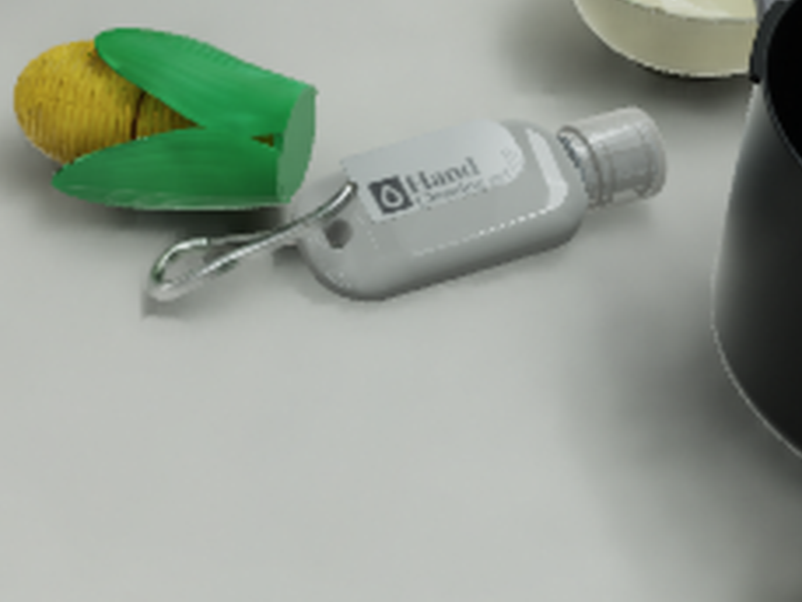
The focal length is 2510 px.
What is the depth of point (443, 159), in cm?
63.4
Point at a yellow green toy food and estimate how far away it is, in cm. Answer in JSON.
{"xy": [257, 148], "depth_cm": 61.7}
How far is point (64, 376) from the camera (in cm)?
59.1
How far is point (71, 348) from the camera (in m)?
0.599
